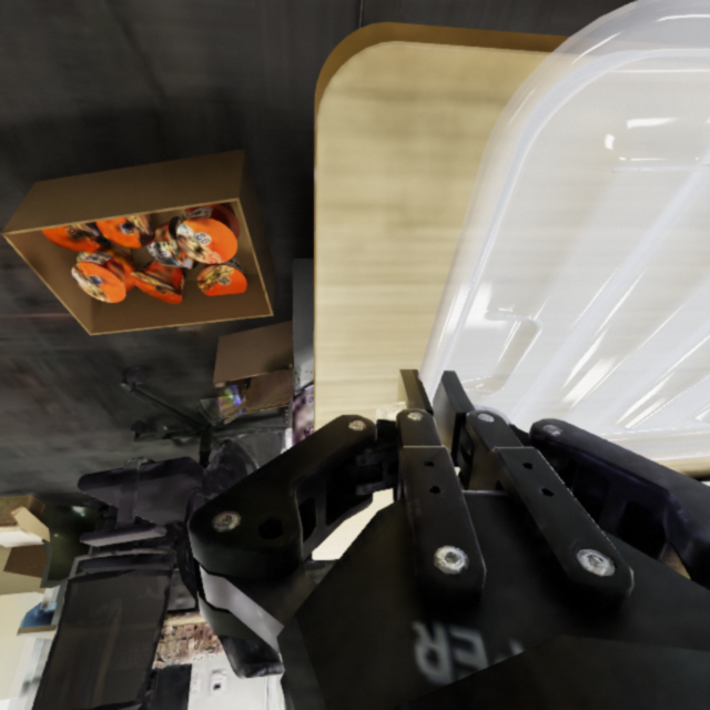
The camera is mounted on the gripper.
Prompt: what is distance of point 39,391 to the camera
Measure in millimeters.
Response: roughly 1661 mm

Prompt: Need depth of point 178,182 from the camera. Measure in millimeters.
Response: roughly 929 mm

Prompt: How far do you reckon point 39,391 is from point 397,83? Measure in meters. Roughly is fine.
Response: roughly 2.03 m

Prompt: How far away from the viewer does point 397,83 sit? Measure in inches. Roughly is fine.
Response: roughly 5 in

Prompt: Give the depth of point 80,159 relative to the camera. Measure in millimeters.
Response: roughly 968 mm

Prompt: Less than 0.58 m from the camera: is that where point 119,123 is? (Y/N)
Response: N

